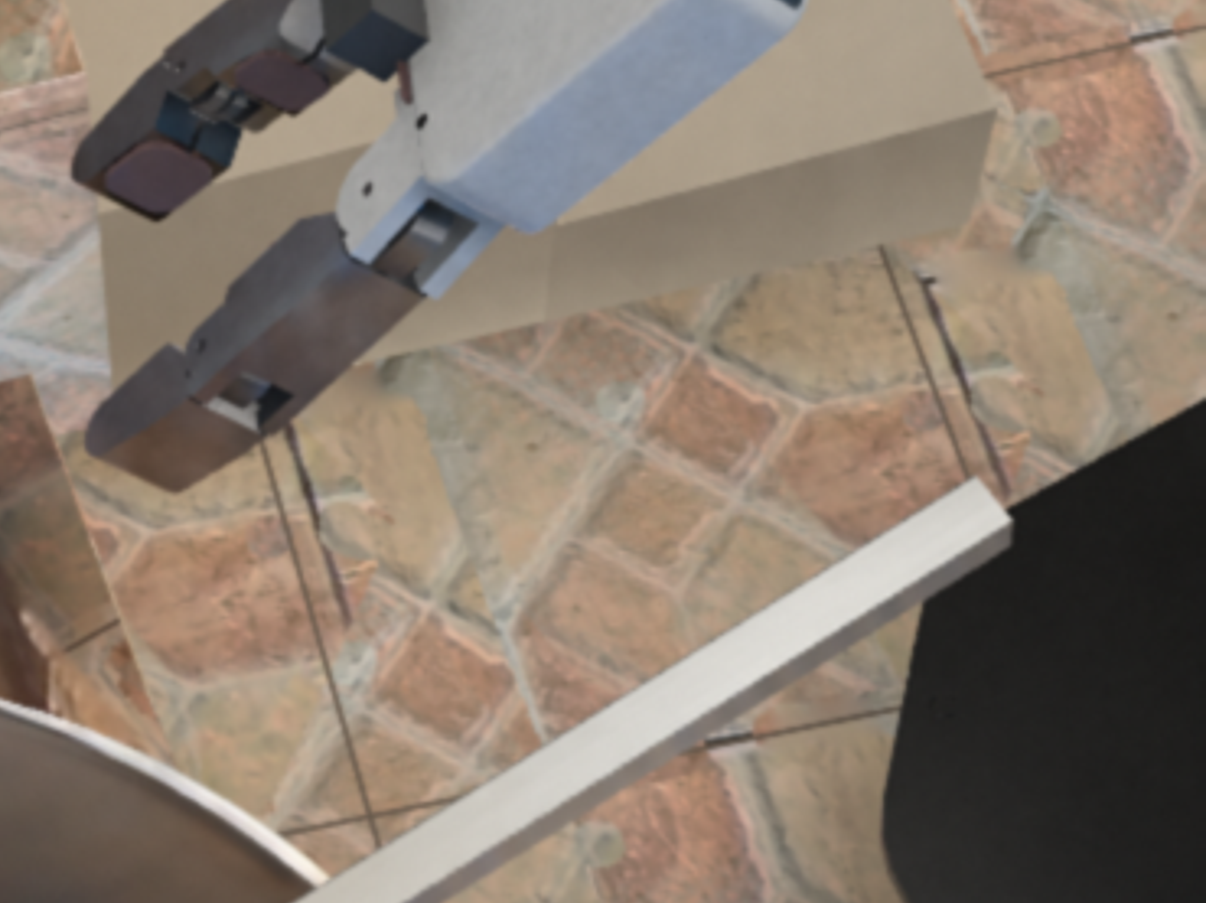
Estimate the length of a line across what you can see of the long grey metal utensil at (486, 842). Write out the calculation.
Physical span ≈ 2.7 cm
Edge pixels: (459, 798), (501, 866)
Span in the image = sqrt((501 - 459)^2 + (866 - 798)^2) = 80 px
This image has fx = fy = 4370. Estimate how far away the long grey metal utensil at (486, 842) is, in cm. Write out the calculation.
Distance from the camera = focal length * physical span / span in the image = 4370 * 2.7 / 80 = 147.5 cm
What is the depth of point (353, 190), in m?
1.334
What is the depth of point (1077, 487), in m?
2.118
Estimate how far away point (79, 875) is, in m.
1.534
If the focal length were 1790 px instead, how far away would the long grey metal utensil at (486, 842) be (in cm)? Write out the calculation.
Distance from the camera = focal length * physical span / span in the image = 1790 * 2.7 / 80 = 60.4 cm
